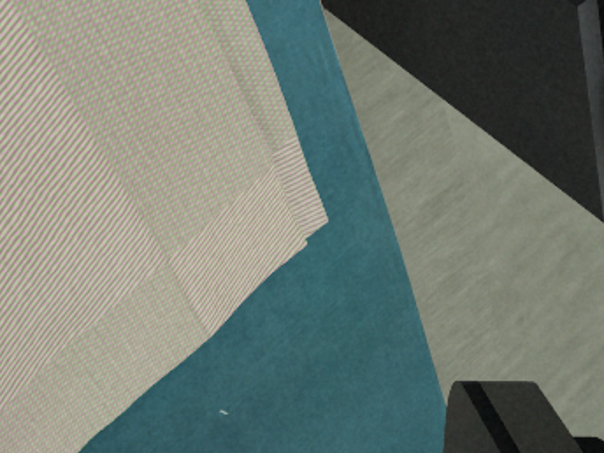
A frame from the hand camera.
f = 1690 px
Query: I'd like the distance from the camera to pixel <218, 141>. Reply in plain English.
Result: Looks like 0.554 m.
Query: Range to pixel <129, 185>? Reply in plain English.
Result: Roughly 0.537 m from the viewpoint.
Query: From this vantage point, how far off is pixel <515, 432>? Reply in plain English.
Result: Roughly 0.139 m.
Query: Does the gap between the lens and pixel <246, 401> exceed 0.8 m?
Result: Nope
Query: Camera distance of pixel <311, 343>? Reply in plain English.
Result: It's 0.668 m away.
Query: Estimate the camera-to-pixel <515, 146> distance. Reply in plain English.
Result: Depth: 0.788 m.
